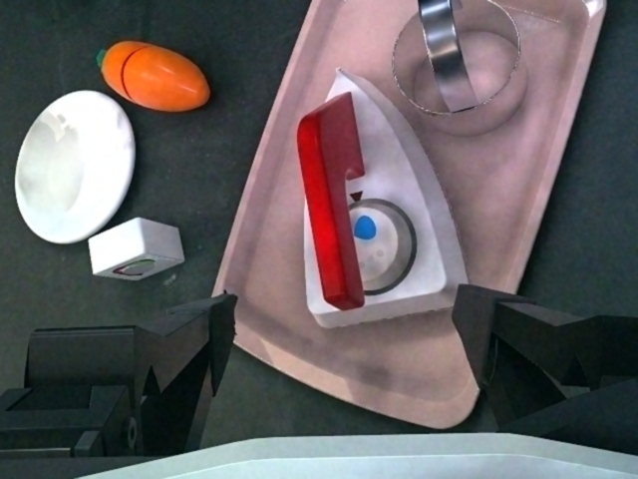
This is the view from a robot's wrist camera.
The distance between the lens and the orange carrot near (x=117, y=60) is 0.355 metres.
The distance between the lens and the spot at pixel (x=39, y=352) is 0.106 metres.
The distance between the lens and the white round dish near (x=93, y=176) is 0.395 metres.
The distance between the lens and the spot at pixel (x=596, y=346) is 0.106 metres.
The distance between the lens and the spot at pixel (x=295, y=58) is 0.334 metres.
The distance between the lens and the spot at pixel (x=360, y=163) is 0.282 metres.
